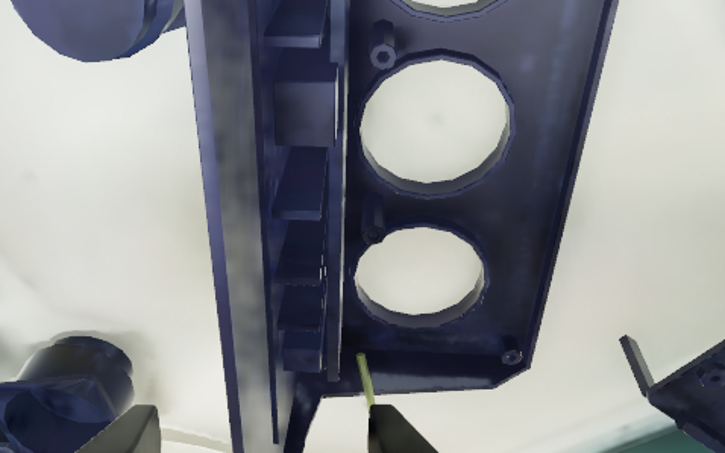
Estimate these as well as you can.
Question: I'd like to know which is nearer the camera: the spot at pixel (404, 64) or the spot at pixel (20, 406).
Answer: spot at pixel (404, 64)

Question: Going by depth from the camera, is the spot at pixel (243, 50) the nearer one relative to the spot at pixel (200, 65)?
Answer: no

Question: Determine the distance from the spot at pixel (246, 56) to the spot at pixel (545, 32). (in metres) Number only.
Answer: 0.090

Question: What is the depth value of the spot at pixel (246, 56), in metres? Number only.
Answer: 0.119

